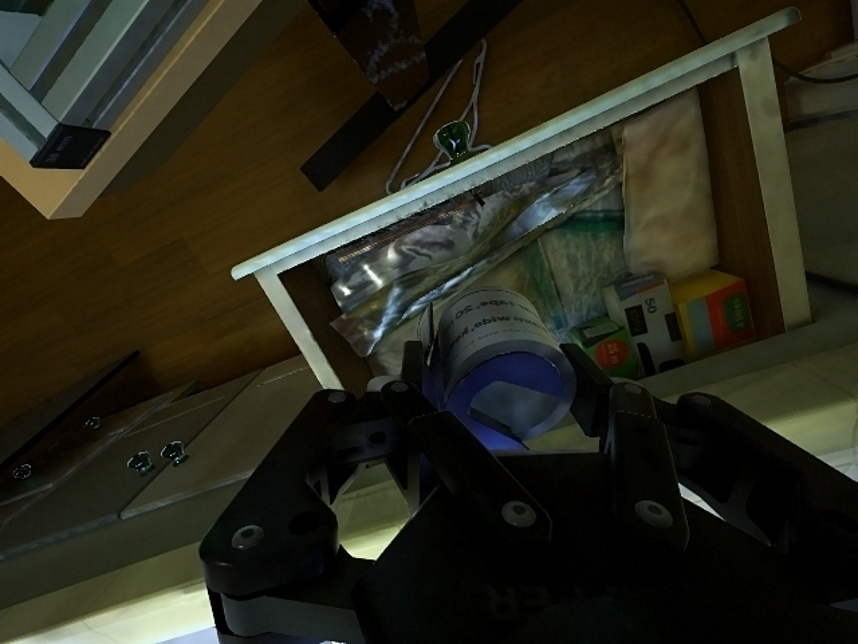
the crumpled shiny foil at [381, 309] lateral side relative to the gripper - Left.
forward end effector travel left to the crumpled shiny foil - 224 mm.
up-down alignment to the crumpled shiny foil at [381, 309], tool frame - 51 mm down.
